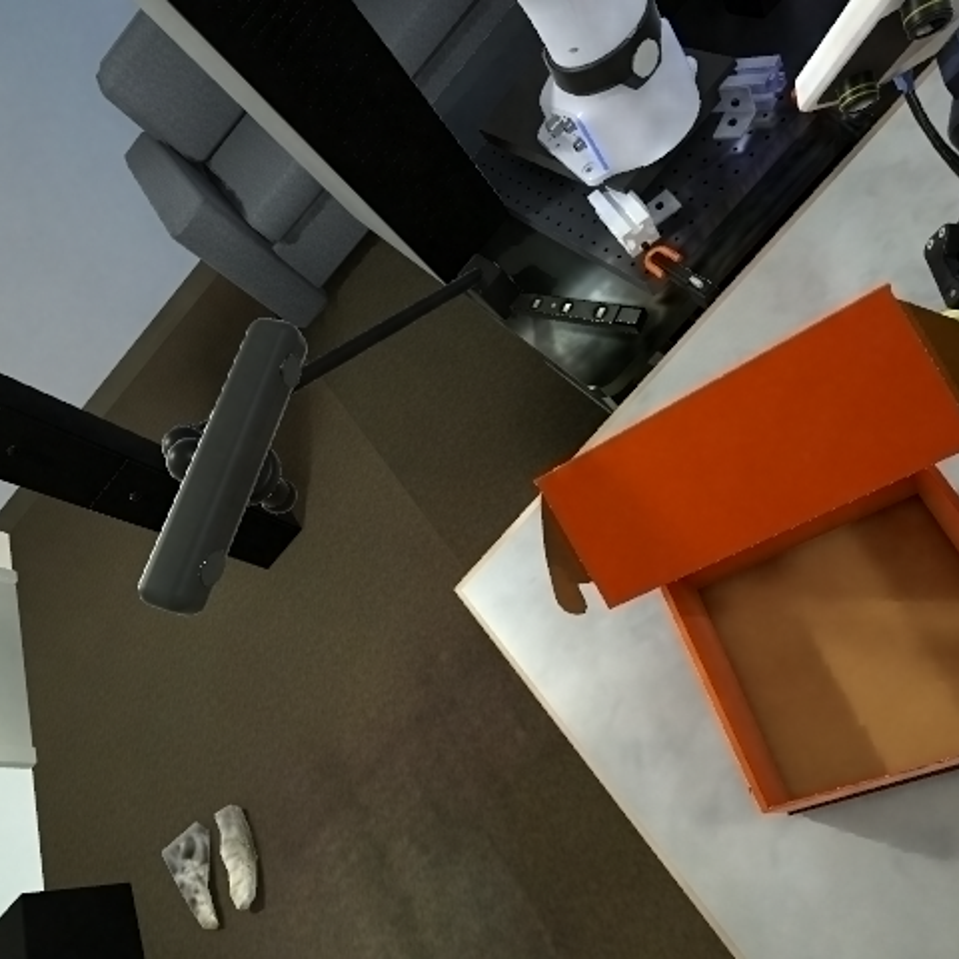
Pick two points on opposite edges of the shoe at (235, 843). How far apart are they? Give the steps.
Physical span ≈ 23.9 cm
Edges: (227, 807), (250, 902)
Apparent span = sqrt((250 - 227)^2 + (902 - 807)^2) = 98 px
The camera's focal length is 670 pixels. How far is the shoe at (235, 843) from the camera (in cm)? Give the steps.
Depth = focal length * physical span / apparent span = 670 * 23.9 / 98 = 163.4 cm
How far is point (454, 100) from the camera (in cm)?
121.3
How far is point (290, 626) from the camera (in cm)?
200.6
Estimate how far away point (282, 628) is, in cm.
202.1
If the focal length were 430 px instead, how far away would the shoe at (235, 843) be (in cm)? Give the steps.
Depth = focal length * physical span / apparent span = 430 * 23.9 / 98 = 104.9 cm
